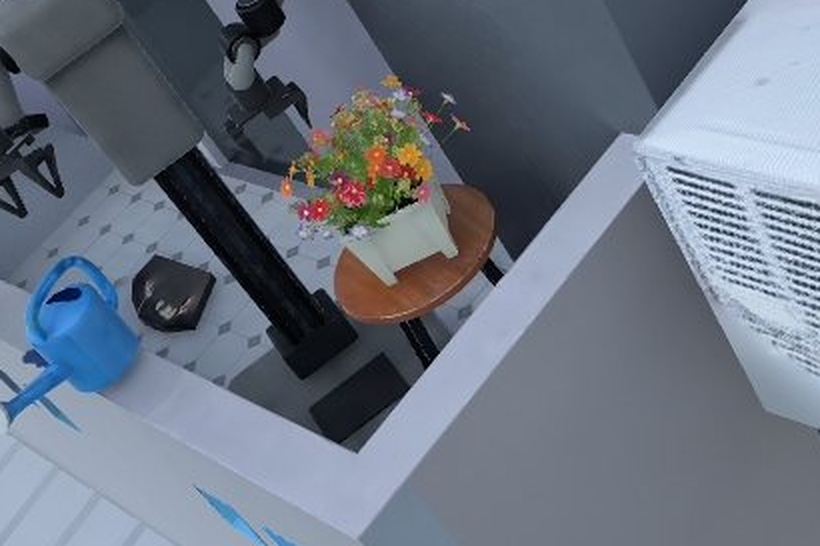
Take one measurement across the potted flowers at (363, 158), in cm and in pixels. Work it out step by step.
Actual size ≈ 30.0 cm
Endpoints: (355, 92), (378, 277)
Apparent size = √((378 − 355)² + (277 − 92)²) = 186 px
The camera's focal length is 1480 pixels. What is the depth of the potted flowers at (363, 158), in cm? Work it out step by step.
Depth = focal length × actual size / apparent size = 1480 × 30.0 / 186 = 238.7 cm
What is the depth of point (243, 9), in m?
2.303
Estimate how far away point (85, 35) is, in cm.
248.6
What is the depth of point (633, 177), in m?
2.108
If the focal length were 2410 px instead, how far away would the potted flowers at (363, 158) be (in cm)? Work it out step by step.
Depth = focal length × actual size / apparent size = 2410 × 30.0 / 186 = 388.7 cm
